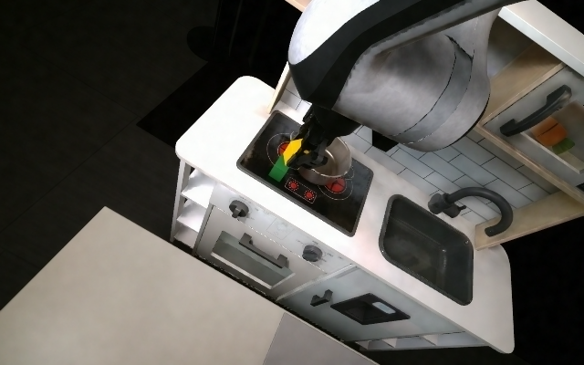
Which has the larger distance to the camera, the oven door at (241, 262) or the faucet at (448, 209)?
the oven door

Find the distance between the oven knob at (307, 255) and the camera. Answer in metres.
around 0.628 m

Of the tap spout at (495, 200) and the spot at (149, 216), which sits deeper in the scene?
the spot at (149, 216)

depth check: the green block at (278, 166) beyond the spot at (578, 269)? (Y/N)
N

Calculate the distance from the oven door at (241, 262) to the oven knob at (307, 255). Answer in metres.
around 0.334 m

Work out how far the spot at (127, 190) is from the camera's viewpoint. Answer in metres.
around 1.037 m

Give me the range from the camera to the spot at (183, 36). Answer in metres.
around 1.498 m

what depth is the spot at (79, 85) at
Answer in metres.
around 1.160 m

